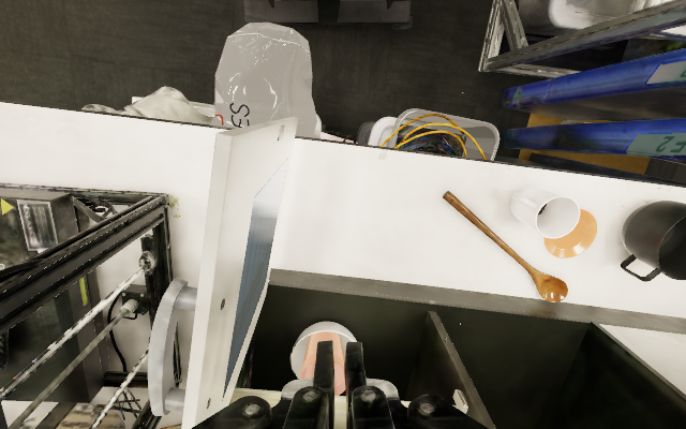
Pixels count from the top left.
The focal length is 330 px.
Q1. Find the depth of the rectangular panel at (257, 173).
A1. ~23 centimeters

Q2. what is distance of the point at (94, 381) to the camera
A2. ~62 centimeters

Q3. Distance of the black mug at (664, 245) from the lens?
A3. ~64 centimeters

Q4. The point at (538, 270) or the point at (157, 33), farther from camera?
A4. the point at (157, 33)

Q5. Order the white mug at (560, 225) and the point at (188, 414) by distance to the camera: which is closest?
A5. the point at (188, 414)

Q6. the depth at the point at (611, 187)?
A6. ~60 centimeters

